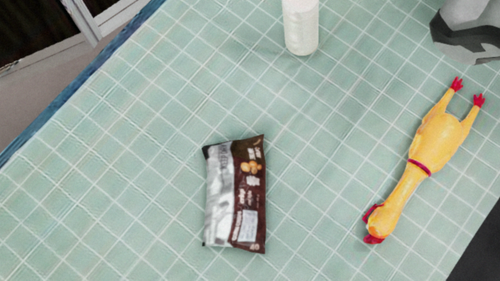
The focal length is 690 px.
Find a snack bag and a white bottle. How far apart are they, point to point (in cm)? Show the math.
Snack bag: pixel (236, 162), depth ~ 113.2 cm
White bottle: pixel (305, 33), depth ~ 117.0 cm
Gap in the image plane ~ 24.0 cm
Depth gap = 117.0 - 113.2 = 3.8 cm
Total distance = sqrt(gap in the image plane**2 + depth gap**2) = sqrt(24.0**2 + 3.8**2) = 24.3 cm
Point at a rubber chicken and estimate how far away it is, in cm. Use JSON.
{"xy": [445, 134], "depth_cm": 112.4}
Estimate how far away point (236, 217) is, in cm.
109.5
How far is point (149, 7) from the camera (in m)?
1.296
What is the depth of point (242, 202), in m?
1.105
